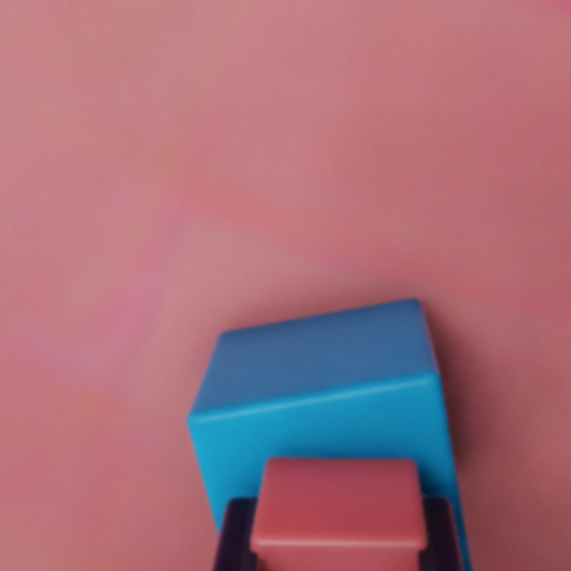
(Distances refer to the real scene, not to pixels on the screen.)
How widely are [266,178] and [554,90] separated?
2.65 inches

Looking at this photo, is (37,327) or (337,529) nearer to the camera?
(337,529)

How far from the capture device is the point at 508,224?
0.206m

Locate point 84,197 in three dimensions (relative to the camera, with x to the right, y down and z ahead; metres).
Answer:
(-0.046, -0.020, 0.211)

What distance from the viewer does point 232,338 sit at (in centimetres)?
21.0

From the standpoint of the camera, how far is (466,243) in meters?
0.208

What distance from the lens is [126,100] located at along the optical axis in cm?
20.4

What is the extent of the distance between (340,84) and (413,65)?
0.054 ft

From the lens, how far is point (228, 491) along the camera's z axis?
176mm

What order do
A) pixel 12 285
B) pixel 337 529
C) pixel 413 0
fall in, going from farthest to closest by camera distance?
1. pixel 12 285
2. pixel 413 0
3. pixel 337 529

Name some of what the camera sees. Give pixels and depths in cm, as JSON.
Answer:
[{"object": "small red block", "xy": [308, 539], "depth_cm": 14.3}]

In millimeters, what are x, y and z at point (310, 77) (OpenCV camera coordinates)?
(6, -45, 200)

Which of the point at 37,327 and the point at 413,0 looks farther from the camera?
the point at 37,327

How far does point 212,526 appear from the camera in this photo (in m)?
0.235

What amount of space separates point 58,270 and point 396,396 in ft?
0.304

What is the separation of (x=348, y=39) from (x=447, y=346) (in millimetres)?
75

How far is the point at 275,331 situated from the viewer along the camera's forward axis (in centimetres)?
20.8

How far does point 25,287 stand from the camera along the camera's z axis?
21.8 centimetres
